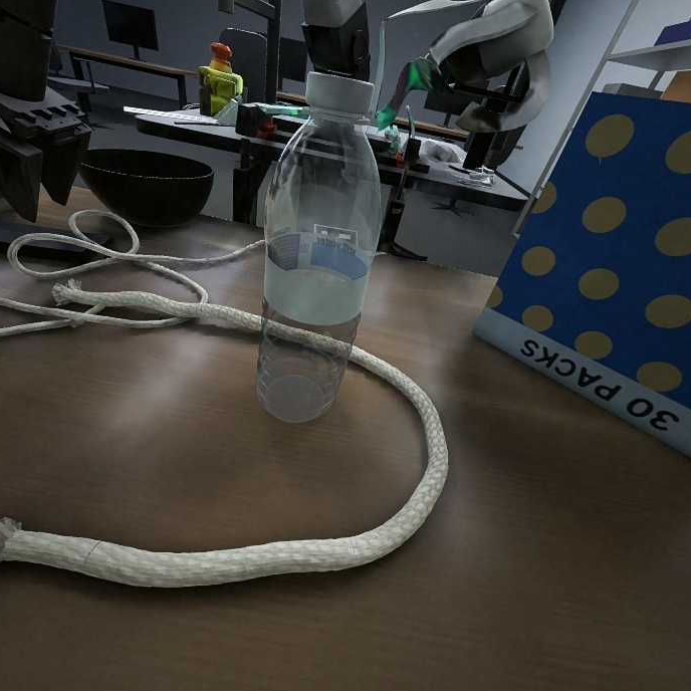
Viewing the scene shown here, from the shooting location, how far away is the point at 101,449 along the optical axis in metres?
0.193

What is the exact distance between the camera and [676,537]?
0.231 meters

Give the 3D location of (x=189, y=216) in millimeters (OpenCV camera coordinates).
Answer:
(-222, -183, 441)

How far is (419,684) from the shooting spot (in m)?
0.147

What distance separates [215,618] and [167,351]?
190mm

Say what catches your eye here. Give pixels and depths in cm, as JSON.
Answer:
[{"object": "thin white cord", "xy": [104, 251], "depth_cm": 32.6}, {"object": "black round container", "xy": [144, 175], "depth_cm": 48.5}, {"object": "water bottle", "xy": [300, 254], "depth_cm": 14.6}]

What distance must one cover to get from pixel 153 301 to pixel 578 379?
0.410 m

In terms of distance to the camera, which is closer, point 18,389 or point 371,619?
point 371,619

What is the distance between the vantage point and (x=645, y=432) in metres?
0.308

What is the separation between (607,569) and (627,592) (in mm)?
12

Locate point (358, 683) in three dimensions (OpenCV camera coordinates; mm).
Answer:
(5, 144, 143)

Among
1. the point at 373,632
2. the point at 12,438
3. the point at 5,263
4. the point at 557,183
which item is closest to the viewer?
the point at 373,632

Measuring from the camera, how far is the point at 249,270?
39.4 centimetres

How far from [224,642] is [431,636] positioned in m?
0.096

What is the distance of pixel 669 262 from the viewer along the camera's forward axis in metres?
0.256

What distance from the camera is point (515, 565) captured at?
194mm

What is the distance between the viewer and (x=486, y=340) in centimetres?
37.4

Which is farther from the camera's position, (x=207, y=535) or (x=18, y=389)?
(x=18, y=389)
